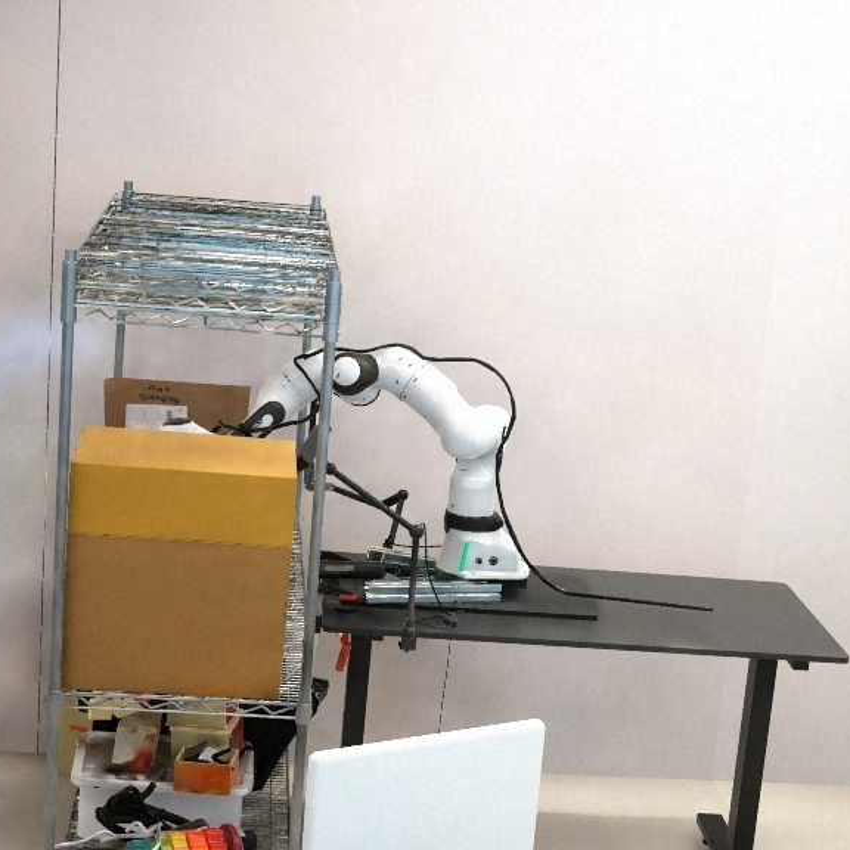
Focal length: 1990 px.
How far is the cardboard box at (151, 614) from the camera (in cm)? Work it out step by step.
Actual span ≈ 44.5 cm
Opposite edges: (63, 610), (286, 622)
Span in pixels = √((286 − 63)² + (622 − 610)²) = 223 px
Distance = focal length × actual span / span in pixels = 1990 × 44.5 / 223 = 397.1 cm
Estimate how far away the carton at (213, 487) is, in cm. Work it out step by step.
Actual span ≈ 44.8 cm
Opposite edges: (69, 478), (296, 493)
Span in pixels = √((296 − 69)² + (493 − 478)²) = 227 px
Distance = focal length × actual span / span in pixels = 1990 × 44.8 / 227 = 392.7 cm
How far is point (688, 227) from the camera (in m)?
5.393
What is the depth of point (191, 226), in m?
4.600
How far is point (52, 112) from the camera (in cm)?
514.0
